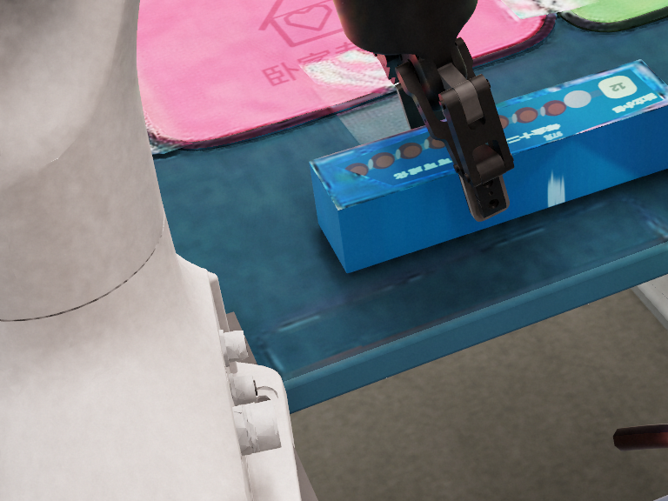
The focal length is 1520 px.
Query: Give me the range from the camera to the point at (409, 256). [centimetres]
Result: 87.7cm.
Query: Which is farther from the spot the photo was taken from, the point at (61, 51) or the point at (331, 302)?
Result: That's the point at (331, 302).
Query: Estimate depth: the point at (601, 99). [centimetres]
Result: Around 89.0cm.
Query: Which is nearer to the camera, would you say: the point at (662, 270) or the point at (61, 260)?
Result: The point at (61, 260), by the look of it.
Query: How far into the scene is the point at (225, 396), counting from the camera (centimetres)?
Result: Somewhere near 67.8cm.
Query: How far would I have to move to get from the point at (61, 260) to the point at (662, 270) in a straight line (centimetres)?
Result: Roughly 39.7cm.
